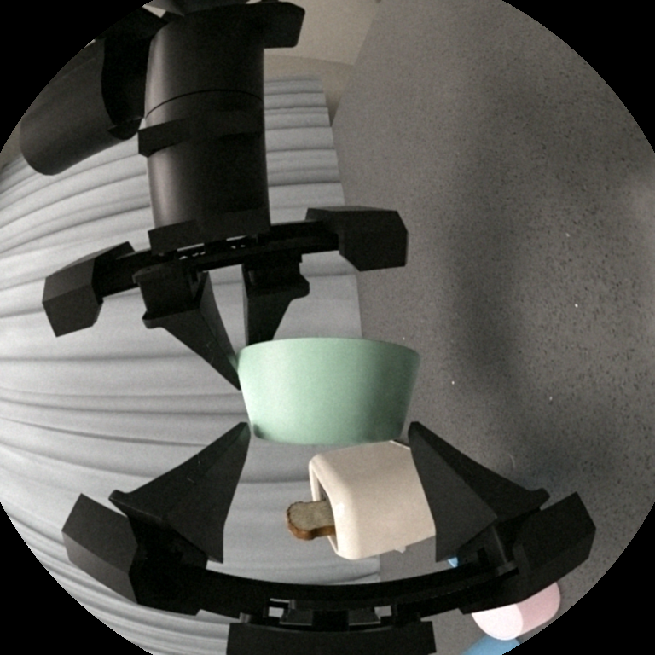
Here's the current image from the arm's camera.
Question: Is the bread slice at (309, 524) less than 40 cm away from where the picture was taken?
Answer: yep

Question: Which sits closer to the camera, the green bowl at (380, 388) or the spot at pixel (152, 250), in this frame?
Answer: the spot at pixel (152, 250)

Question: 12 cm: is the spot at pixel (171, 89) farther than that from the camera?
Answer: nope

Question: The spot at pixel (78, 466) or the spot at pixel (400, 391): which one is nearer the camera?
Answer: the spot at pixel (400, 391)

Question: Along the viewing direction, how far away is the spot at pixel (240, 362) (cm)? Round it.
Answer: 13 cm

